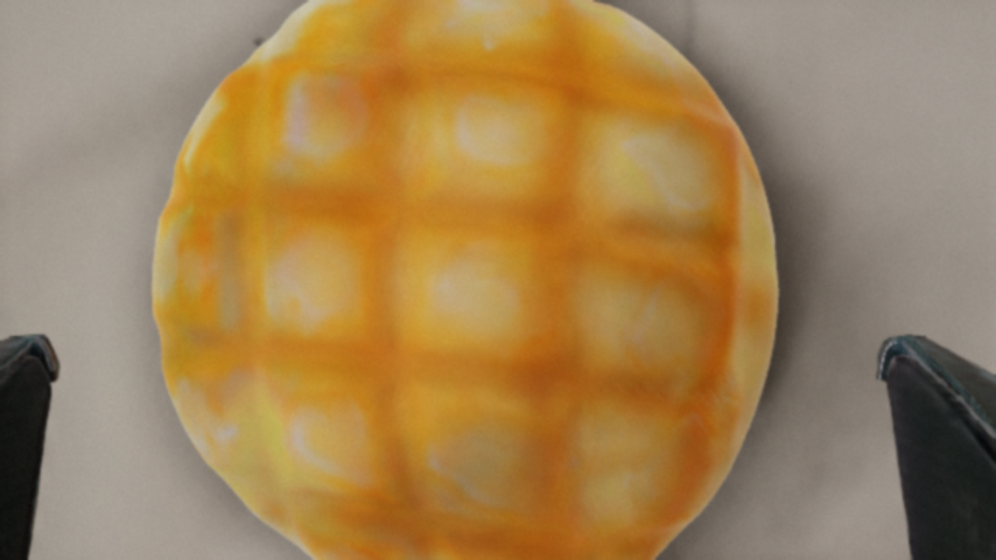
<question>The distance from the gripper fingertips to the spot at pixel (526, 157) is what in centimetres?</question>
<answer>I'd put it at 4.1cm.</answer>
<question>Which way, and how far, should the hand shift sideways to be centered on the spot at pixel (383, 16) in centimetres?</question>
<answer>Close to 1.4cm left.</answer>
<question>How far is the spot at pixel (839, 497) displaced sideways from the gripper fingers in centimetres?</question>
<answer>6.1cm right, more or less.</answer>
<question>What advance is still needed to bring the fingertips level with the spot at pixel (383, 16) in centimetres?</question>
<answer>It's 6.1cm.</answer>
<question>What advance is still needed to bring the fingertips level with the spot at pixel (839, 497) in centimetres?</question>
<answer>2.7cm forward.</answer>
